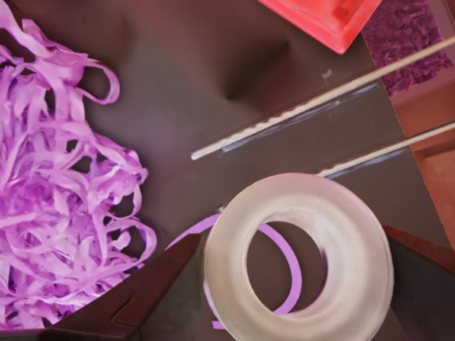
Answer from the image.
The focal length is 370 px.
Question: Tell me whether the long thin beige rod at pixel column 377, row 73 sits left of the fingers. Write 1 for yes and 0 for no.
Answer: 0

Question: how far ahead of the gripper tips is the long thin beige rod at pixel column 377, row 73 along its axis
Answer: Around 14.3 cm forward.

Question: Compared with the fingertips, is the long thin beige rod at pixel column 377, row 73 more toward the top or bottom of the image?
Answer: The long thin beige rod at pixel column 377, row 73 is nearer the top of the image than the fingertips.

